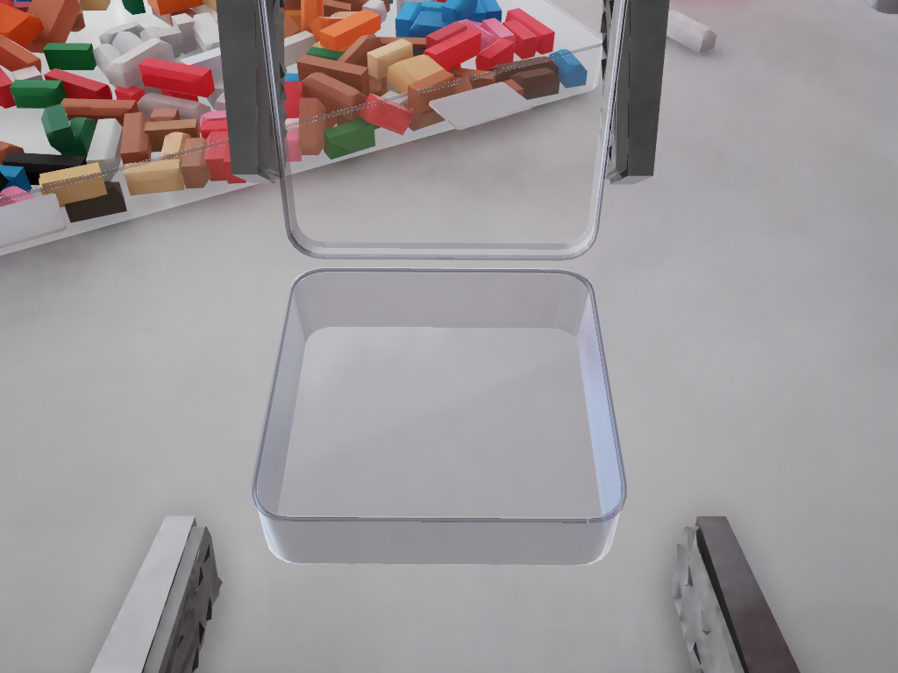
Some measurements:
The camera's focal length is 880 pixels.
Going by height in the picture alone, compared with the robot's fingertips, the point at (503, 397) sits higher.
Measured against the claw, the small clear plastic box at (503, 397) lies right.
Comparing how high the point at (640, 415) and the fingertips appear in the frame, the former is higher.
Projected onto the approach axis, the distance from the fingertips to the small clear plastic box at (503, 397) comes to 3.1 cm.
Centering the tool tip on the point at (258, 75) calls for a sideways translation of 3.2 cm left.
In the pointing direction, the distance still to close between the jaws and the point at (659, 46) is 5.5 cm.
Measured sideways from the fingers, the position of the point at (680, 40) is 8.0 cm right.
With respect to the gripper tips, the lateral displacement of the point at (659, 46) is 3.6 cm right.
